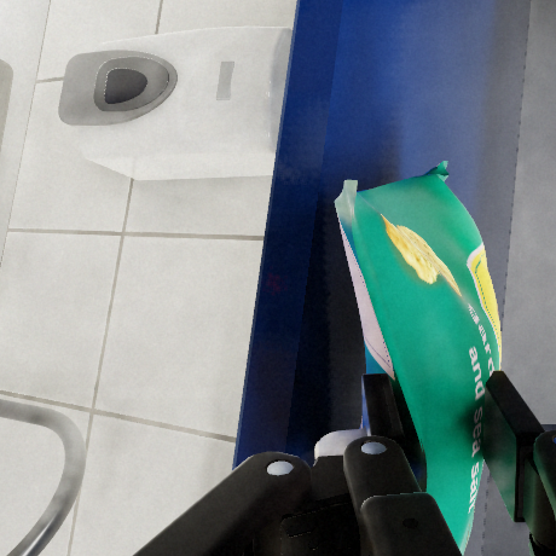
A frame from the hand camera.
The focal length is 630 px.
- Do you know how wide the wall-mounted dispenser at 138,77 is in metres?
- 0.077m
- From this vantage point, how far off is the wall-mounted dispenser at 138,77 in metres?
- 0.606m
